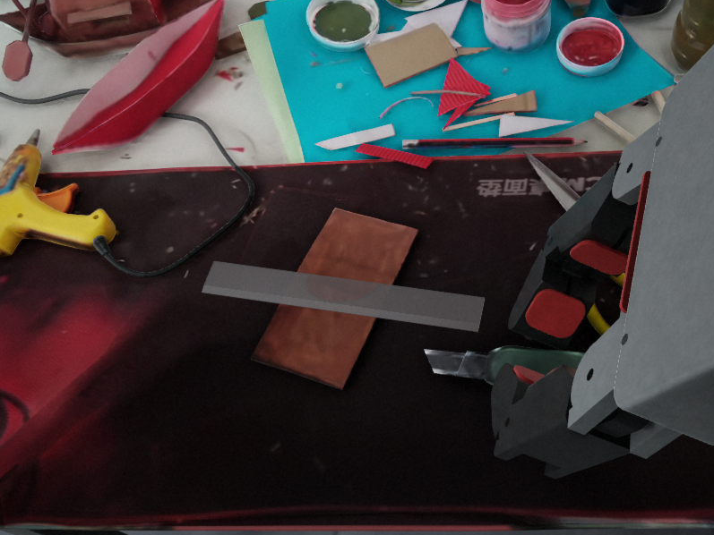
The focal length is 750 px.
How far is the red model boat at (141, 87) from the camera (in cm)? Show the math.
Physical size ≈ 18.7 cm
Edges: (74, 152), (223, 9)
Apparent size = sqrt((223 - 74)^2 + (152 - 9)^2) = 207 px
Depth = focal length * physical size / apparent size = 750 * 18.7 / 207 = 67.8 cm
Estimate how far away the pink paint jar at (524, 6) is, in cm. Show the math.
Physical size ≈ 6.0 cm
Edges: (481, 6), (550, 6)
Apparent size = 550 - 481 = 69 px
Depth = focal length * physical size / apparent size = 750 * 6.0 / 69 = 65.2 cm
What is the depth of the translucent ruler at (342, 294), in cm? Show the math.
Physical size ≈ 20.9 cm
Edges: (208, 275), (481, 314)
Apparent size = sqrt((481 - 208)^2 + (314 - 275)^2) = 276 px
Depth = focal length * physical size / apparent size = 750 * 20.9 / 276 = 56.8 cm
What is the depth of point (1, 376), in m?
0.54
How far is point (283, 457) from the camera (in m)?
0.50
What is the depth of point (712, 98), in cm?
32.2
